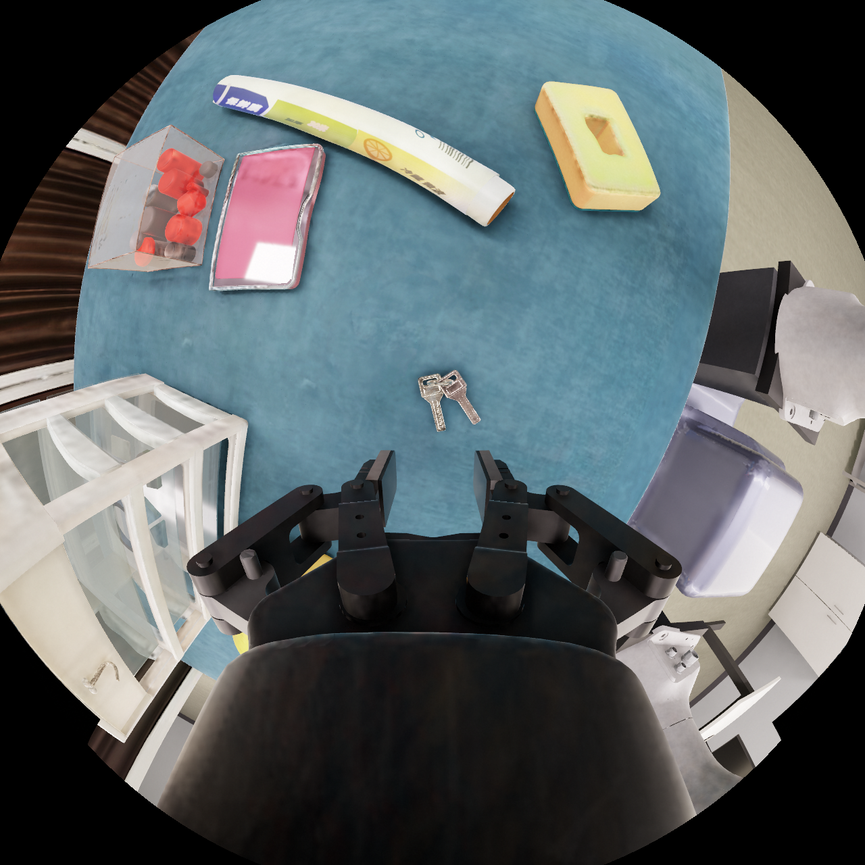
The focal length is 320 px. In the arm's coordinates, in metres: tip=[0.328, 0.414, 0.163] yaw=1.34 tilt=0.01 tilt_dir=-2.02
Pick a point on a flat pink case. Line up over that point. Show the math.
Flat pink case: at (276, 240)
Going straight down, the gripper lands at: (436, 424)
Offset right in the image ~ -0.119 m
Offset up in the image ~ 0.147 m
Image right, in the arm's axes = (cos(yaw), sin(yaw)) = (cos(1.34), sin(1.34)) = (0.229, 0.973)
Image up, in the arm's axes = (-sin(yaw), cos(yaw)) = (-0.973, 0.229)
Move = offset right * image right + offset up * image up = -0.119 * (0.229, 0.973) + 0.147 * (-0.973, 0.229) = (-0.170, -0.082) m
New position = tip + move = (0.328, 0.414) + (-0.170, -0.082) = (0.158, 0.332) m
Distance to move = sqrt((-0.170)**2 + (-0.082)**2) = 0.189 m
Lined up already (within 0.02 m)? 0.189 >= 0.02, so no
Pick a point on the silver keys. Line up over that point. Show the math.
Silver keys: at (452, 388)
Going straight down, the gripper lands at: (436, 424)
Offset right in the image ~ 0.011 m
Offset up in the image ~ 0.027 m
Image right, in the arm's axes = (cos(yaw), sin(yaw)) = (cos(1.34), sin(1.34)) = (0.229, 0.973)
Image up, in the arm's axes = (-sin(yaw), cos(yaw)) = (-0.973, 0.229)
Move = offset right * image right + offset up * image up = 0.011 * (0.229, 0.973) + 0.027 * (-0.973, 0.229) = (-0.024, 0.017) m
New position = tip + move = (0.328, 0.414) + (-0.024, 0.017) = (0.304, 0.431) m
Distance to move = sqrt((-0.024)**2 + 0.017**2) = 0.029 m
Lined up already (within 0.02 m)? 0.029 >= 0.02, so no
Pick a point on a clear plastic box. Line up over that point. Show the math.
Clear plastic box: at (146, 217)
Going straight down, the gripper lands at: (436, 424)
Offset right in the image ~ -0.204 m
Offset up in the image ~ 0.175 m
Image right, in the arm's axes = (cos(yaw), sin(yaw)) = (cos(1.34), sin(1.34)) = (0.229, 0.973)
Image up, in the arm's axes = (-sin(yaw), cos(yaw)) = (-0.973, 0.229)
Move = offset right * image right + offset up * image up = -0.204 * (0.229, 0.973) + 0.175 * (-0.973, 0.229) = (-0.217, -0.158) m
New position = tip + move = (0.328, 0.414) + (-0.217, -0.158) = (0.111, 0.256) m
Distance to move = sqrt((-0.217)**2 + (-0.158)**2) = 0.268 m
Lined up already (within 0.02 m)? 0.268 >= 0.02, so no
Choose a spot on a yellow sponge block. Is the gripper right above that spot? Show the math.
Yellow sponge block: at (578, 115)
Going straight down, the gripper lands at: (436, 424)
Offset right in the image ~ 0.107 m
Offset up in the image ~ 0.248 m
Image right, in the arm's axes = (cos(yaw), sin(yaw)) = (cos(1.34), sin(1.34)) = (0.229, 0.973)
Image up, in the arm's axes = (-sin(yaw), cos(yaw)) = (-0.973, 0.229)
Move = offset right * image right + offset up * image up = 0.107 * (0.229, 0.973) + 0.248 * (-0.973, 0.229) = (-0.217, 0.161) m
New position = tip + move = (0.328, 0.414) + (-0.217, 0.161) = (0.111, 0.575) m
Distance to move = sqrt((-0.217)**2 + 0.161**2) = 0.270 m
Lined up (within 0.02 m)? 0.270 >= 0.02, so no
